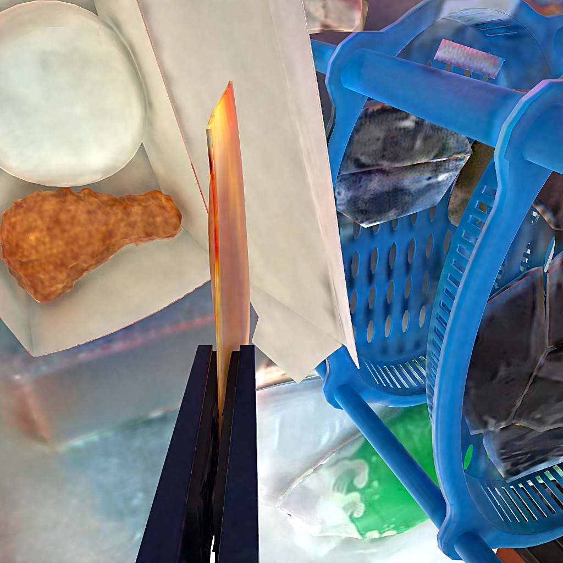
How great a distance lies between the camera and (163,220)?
35.8cm

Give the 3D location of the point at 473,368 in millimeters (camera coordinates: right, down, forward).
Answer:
(92, 42, 299)

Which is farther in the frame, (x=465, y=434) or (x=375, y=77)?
(x=465, y=434)

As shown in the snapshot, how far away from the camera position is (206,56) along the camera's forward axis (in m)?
0.25

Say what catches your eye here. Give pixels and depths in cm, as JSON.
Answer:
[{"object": "orange strip", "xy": [222, 125], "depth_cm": 14.5}]

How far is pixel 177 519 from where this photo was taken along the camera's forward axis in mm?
111

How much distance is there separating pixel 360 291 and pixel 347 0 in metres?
0.23

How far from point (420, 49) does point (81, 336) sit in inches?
10.53

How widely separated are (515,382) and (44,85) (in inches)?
10.42

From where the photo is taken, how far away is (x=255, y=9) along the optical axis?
0.21m

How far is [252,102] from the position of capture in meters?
0.24

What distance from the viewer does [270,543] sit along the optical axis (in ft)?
1.83

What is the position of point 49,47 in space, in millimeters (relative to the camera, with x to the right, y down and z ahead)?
(-106, -107, 287)

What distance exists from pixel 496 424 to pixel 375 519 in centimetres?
25.6

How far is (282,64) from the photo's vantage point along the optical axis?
0.684 ft

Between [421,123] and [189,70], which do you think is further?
[421,123]

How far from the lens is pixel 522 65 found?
0.41 meters
